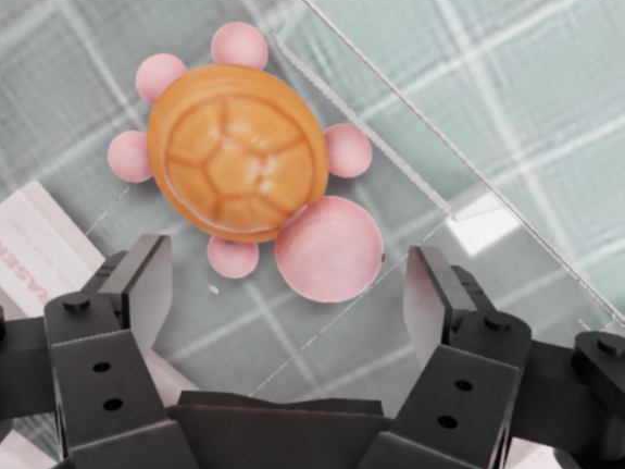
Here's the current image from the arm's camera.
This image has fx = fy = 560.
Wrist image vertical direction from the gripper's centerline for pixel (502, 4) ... Up.
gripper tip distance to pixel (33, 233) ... 7 centimetres.
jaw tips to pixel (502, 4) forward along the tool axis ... 3 centimetres.
